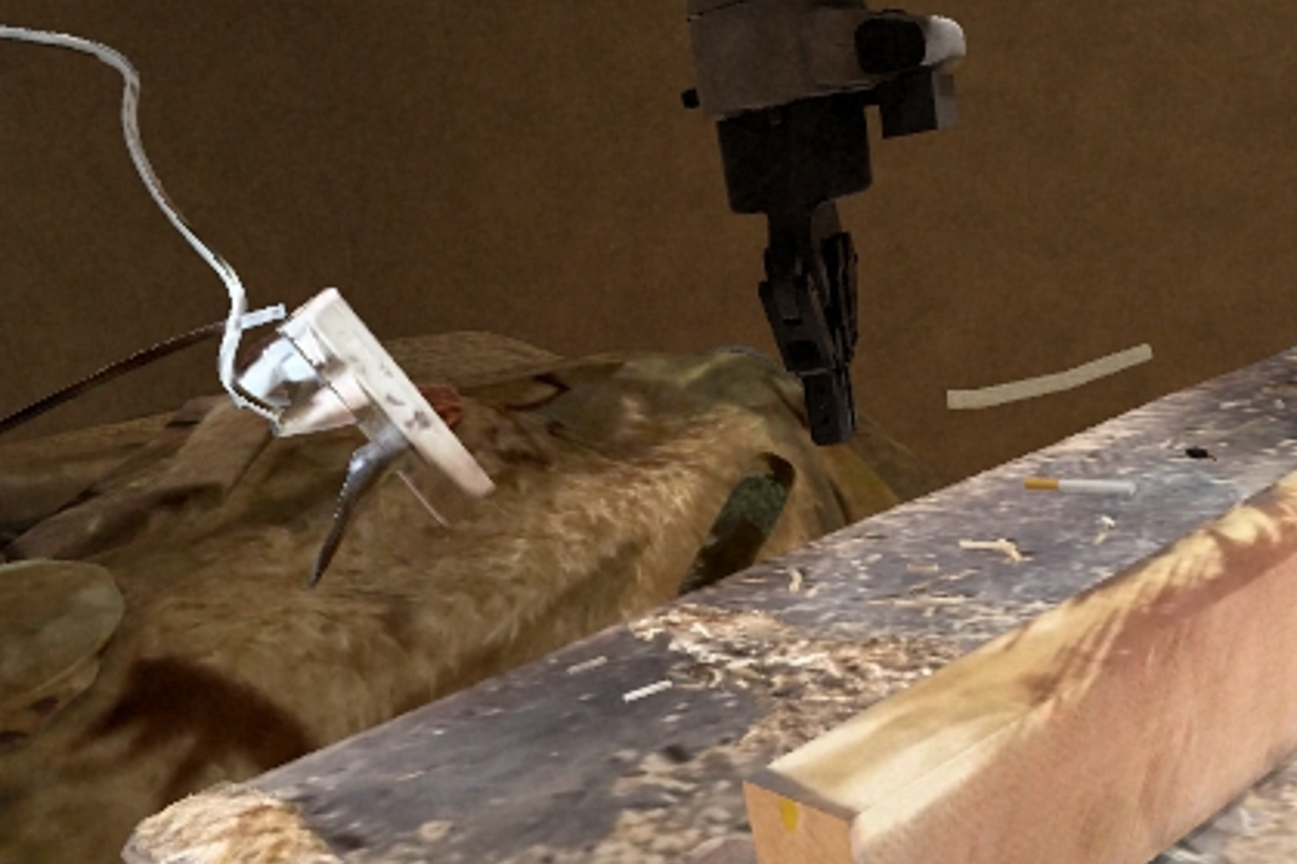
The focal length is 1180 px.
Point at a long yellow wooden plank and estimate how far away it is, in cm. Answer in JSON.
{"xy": [1106, 738], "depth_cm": 35.6}
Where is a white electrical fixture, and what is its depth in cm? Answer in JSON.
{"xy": [273, 379], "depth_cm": 59.2}
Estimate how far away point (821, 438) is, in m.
0.64
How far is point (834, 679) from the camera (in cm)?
55.0
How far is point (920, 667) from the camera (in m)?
0.55
